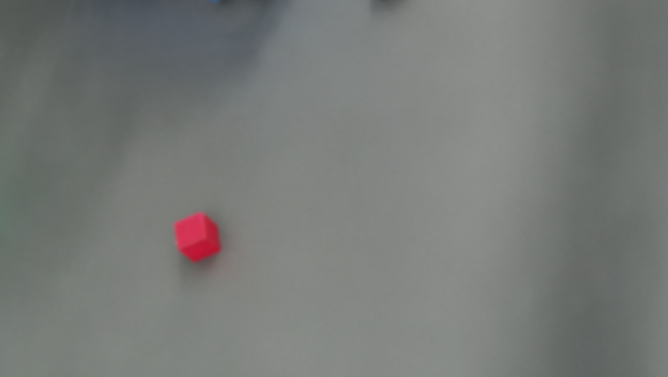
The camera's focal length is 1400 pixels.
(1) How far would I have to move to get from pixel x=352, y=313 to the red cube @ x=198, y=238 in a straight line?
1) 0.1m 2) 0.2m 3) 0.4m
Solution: 2) 0.2m
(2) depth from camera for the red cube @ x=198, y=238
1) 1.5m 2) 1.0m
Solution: 1) 1.5m
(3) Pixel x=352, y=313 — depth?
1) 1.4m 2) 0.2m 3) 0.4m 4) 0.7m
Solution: 1) 1.4m
